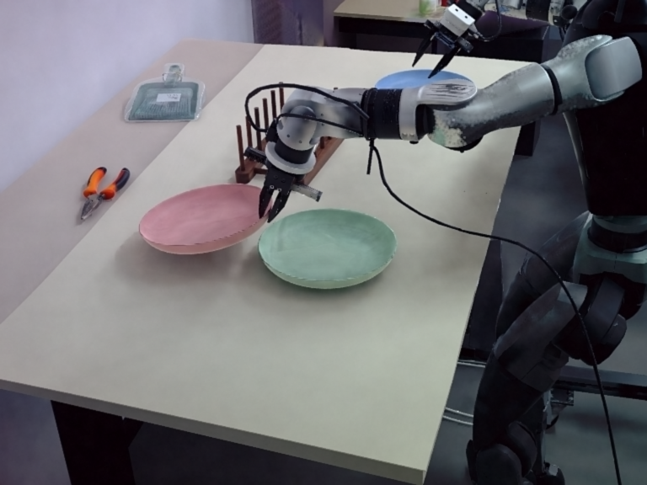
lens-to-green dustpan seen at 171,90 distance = 6 ft
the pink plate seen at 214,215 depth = 4 ft
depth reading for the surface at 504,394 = 5 ft
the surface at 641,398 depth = 7 ft
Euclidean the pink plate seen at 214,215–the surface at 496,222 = 6 ft
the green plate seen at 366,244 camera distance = 4 ft
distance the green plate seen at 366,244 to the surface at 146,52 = 3 ft
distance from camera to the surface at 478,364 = 7 ft
